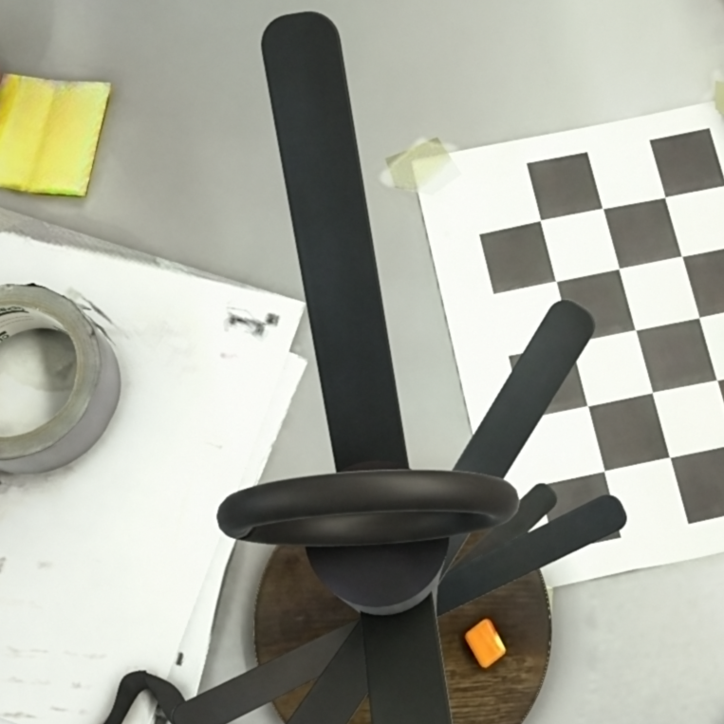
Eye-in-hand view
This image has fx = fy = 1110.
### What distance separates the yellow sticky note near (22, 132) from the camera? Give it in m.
0.717 metres.

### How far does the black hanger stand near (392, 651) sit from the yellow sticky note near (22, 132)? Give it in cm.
62.3 centimetres.

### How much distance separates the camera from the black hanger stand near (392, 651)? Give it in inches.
6.6 inches.

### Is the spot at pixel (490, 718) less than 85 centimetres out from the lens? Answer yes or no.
Yes.

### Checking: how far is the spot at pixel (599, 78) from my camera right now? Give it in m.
0.721 metres.

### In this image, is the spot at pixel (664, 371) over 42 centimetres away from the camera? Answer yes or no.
Yes.

